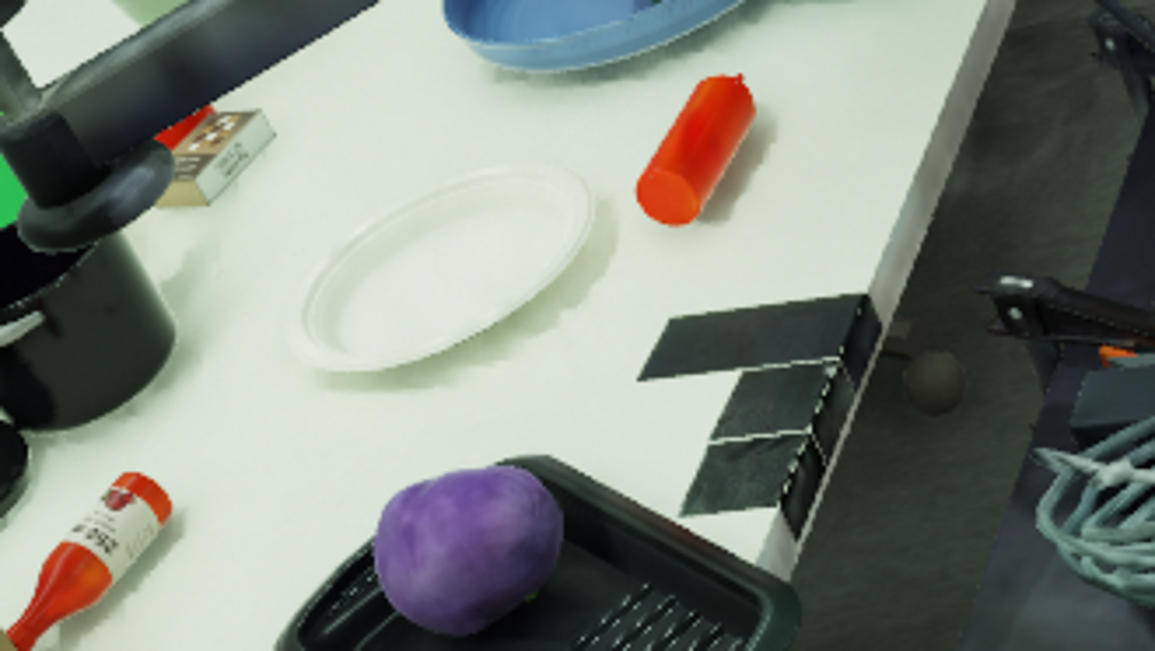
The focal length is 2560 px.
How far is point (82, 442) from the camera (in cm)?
137.4
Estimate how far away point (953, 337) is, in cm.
256.0
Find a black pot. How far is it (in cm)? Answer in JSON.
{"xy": [103, 351], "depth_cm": 136.2}
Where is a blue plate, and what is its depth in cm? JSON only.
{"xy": [554, 33], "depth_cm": 154.4}
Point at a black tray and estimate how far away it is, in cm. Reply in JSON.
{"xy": [645, 638], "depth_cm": 104.4}
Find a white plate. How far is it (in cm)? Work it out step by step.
Position in the image: (453, 229)
Opposite edges: (287, 343), (590, 191)
Span in pixels = √((590 − 287)² + (343 − 191)²) = 339 px
True span ≈ 17.7 cm
Depth = focal length × true span ÷ span in pixels = 2560 × 17.7 ÷ 339 = 133.7 cm
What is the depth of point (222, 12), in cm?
73.4
